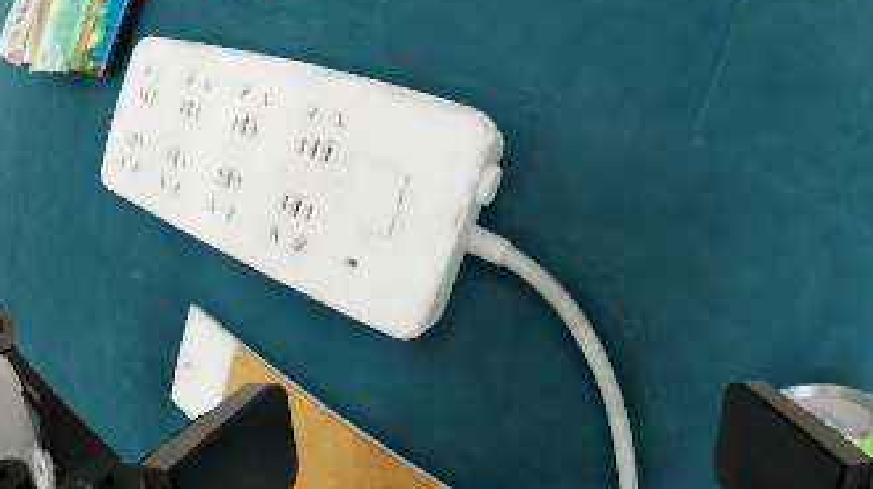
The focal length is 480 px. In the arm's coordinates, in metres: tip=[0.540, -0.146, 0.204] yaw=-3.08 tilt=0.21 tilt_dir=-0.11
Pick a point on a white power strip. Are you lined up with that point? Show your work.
White power strip: at (212, 167)
Spot straight below the gripper: (555, 322)
Gap right in the picture ≈ -0.151 m
Gap up in the picture ≈ 0.069 m
Picture right, in the arm's axes = (cos(yaw), sin(yaw)) = (cos(-3.08), sin(-3.08)) = (-0.998, -0.062)
Picture up, in the arm's axes = (-sin(yaw), cos(yaw)) = (0.062, -0.998)
Move = gap right × picture right + gap up × picture up = -0.151 × (-0.998, -0.062) + 0.069 × (0.062, -0.998) = (0.155, -0.060) m
Target = tip + move = (0.540, -0.146) + (0.155, -0.060) = (0.695, -0.206) m
Length of the move = √(0.155² + (-0.060)²) = 0.166 m
Lined up (within 0.02 m)? 0.166 ≥ 0.02, so no
